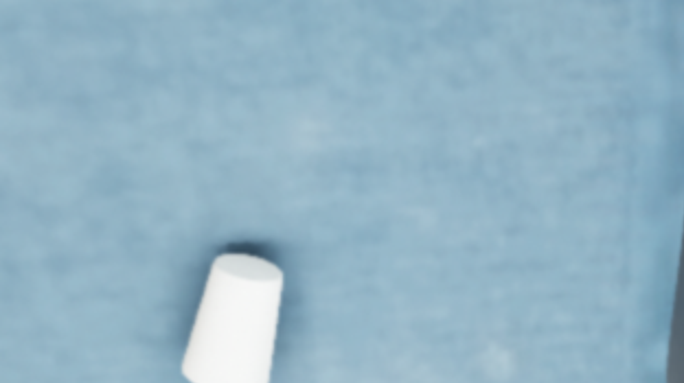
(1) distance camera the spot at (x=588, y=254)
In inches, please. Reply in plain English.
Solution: From where the picture was taken, the spot at (x=588, y=254) is about 17.5 inches away.
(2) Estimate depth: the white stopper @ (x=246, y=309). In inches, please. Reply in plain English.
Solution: From the look of it, the white stopper @ (x=246, y=309) is 16.7 inches from the camera.
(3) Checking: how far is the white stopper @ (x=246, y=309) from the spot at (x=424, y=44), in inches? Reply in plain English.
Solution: The 3D distance between the white stopper @ (x=246, y=309) and the spot at (x=424, y=44) comes to 2.7 inches.
